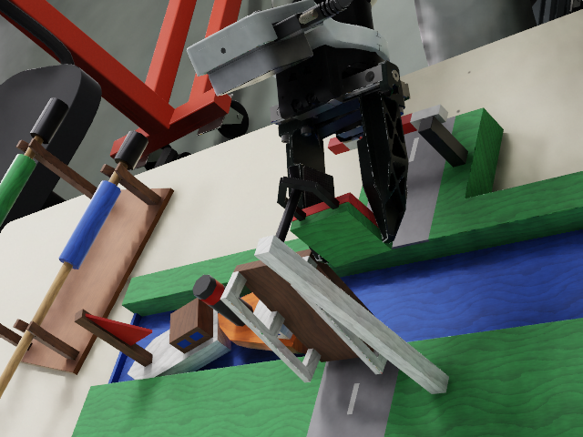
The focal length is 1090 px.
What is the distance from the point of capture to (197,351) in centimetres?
77.6

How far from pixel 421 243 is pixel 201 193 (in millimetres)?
310

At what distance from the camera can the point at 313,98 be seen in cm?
56.6

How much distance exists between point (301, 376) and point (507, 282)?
0.14 meters

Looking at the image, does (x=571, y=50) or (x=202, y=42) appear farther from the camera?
(x=571, y=50)

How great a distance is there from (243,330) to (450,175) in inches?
7.09

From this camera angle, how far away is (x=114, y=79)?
2.43 m

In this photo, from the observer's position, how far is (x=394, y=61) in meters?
2.32

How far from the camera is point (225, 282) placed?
2.615 feet

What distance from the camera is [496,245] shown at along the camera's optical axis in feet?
2.17

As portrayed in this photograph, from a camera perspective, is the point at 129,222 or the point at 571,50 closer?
the point at 571,50

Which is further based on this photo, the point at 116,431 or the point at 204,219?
the point at 204,219

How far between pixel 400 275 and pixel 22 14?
1.73m

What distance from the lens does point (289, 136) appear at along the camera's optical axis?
595 mm

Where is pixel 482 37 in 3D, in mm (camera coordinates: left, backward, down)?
(-178, -1018, -169)

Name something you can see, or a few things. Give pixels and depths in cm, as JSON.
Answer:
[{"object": "boat hook", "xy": [97, 205], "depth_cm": 93.5}, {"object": "rod", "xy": [18, 170], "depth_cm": 97.7}, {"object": "yacht", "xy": [184, 340], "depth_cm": 77.4}]

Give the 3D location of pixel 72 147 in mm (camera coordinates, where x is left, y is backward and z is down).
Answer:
(417, -2078, -136)

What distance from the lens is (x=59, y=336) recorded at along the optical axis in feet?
3.15
